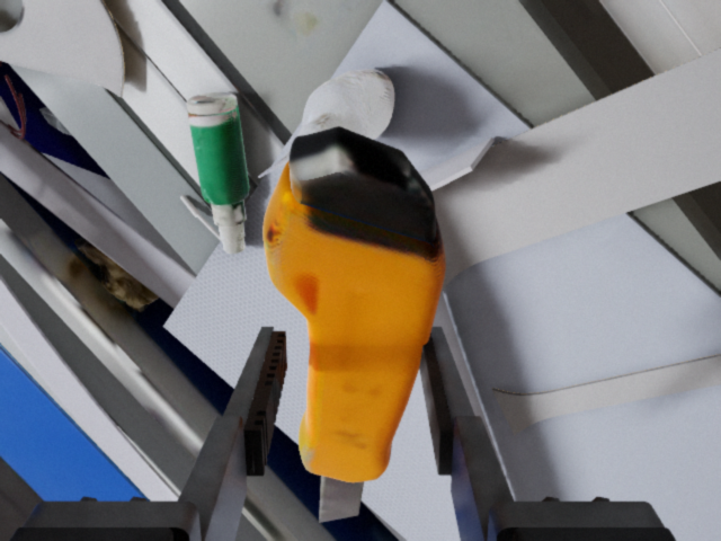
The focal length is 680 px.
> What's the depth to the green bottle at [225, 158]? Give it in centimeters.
40.8 centimeters.
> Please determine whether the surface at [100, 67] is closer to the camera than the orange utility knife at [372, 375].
Nope.
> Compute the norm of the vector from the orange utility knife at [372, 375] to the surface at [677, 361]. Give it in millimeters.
253 millimeters.
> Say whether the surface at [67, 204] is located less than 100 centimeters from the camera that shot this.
Yep.
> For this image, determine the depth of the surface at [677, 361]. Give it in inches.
15.0 inches.
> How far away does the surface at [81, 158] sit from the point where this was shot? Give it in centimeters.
63.2 centimeters.
